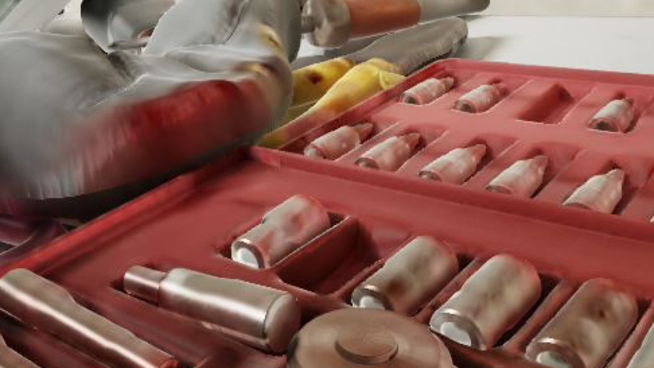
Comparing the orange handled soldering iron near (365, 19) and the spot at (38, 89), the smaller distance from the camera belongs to the spot at (38, 89).
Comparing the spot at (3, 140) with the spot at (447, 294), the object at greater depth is the spot at (3, 140).
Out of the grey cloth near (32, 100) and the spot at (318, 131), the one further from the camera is the spot at (318, 131).
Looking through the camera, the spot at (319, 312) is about fourteen centimetres away.
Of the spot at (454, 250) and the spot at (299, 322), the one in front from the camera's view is the spot at (299, 322).
